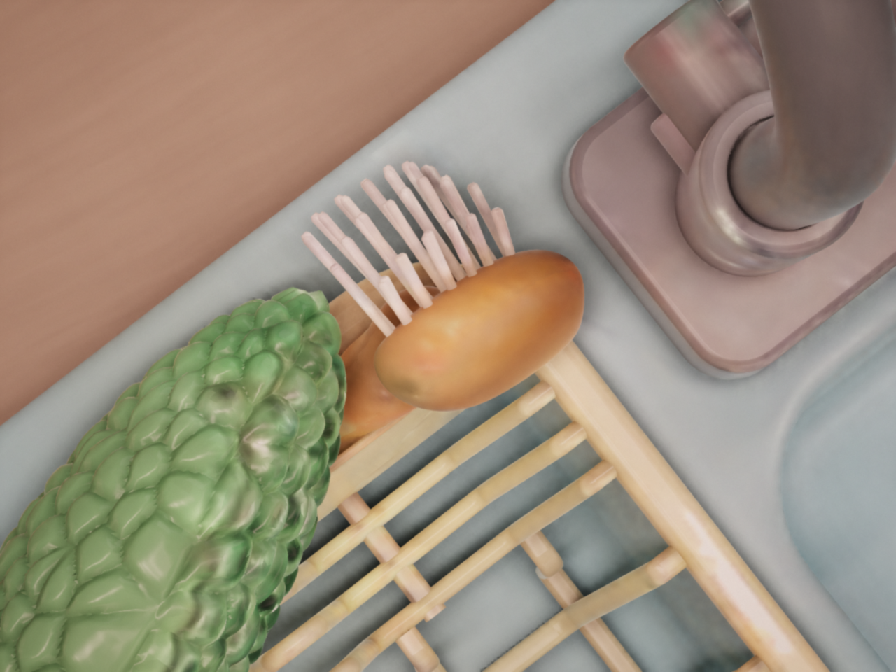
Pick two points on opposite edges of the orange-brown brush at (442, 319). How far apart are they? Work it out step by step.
Physical span ≈ 4.4 cm
Edge pixels: (386, 165), (474, 405)
Apparent span = √((474 - 386)² + (405 - 165)²) = 256 px
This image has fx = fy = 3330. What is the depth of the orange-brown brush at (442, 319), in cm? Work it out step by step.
Distance = focal length · physical span / apparent span = 3330 · 4.4 / 256 = 57.2 cm
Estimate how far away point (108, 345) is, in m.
0.585
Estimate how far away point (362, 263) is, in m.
0.552
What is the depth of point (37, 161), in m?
0.695
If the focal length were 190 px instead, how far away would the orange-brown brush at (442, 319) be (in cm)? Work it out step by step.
Distance = focal length · physical span / apparent span = 190 · 4.4 / 256 = 3.3 cm
